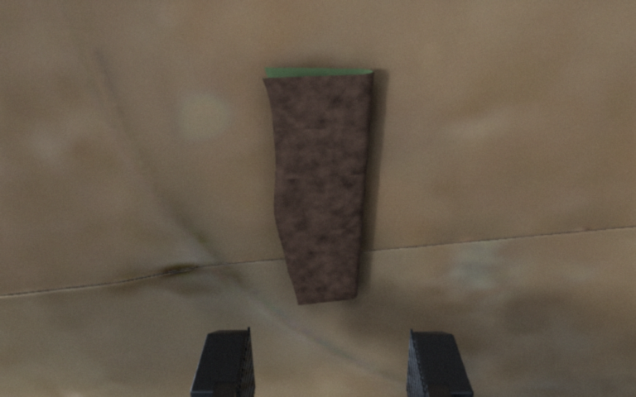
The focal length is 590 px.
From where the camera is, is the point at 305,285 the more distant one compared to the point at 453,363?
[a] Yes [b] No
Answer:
a
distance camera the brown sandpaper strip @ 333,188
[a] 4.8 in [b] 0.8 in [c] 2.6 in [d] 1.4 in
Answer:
a
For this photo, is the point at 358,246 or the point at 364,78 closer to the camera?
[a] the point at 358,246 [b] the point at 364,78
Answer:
b
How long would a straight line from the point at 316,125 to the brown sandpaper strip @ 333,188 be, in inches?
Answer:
0.6 in
